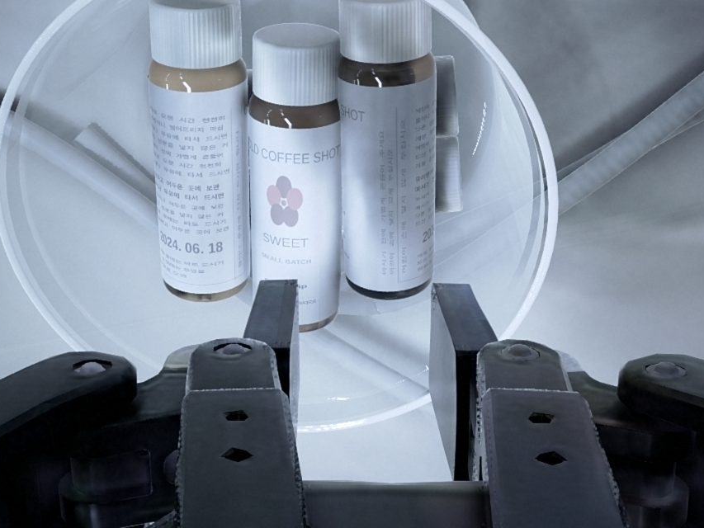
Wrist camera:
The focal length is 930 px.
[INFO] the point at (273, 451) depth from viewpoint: 90 mm.
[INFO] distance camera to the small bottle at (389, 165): 220 mm.
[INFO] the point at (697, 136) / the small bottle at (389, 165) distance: 98 mm.
